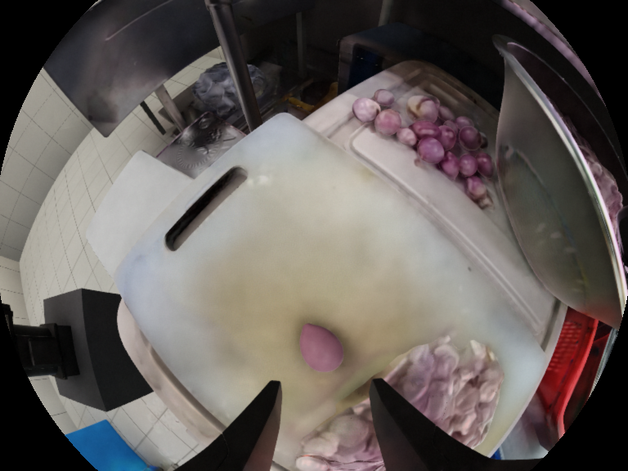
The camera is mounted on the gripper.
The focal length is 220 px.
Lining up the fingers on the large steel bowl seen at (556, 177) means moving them 128 millimeters right and 95 millimeters up.
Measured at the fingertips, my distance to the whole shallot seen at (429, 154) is 185 millimeters.
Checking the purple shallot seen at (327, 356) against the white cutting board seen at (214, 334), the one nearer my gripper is the purple shallot.
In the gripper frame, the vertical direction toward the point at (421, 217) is up.
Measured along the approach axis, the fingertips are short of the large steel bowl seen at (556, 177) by 5 millimeters.
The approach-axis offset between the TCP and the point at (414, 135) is 123 millimeters.
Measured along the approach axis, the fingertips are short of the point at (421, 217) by 84 millimeters.
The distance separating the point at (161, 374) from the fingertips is 144 millimeters.
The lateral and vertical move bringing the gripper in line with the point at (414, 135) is 88 millimeters right and 137 millimeters up.
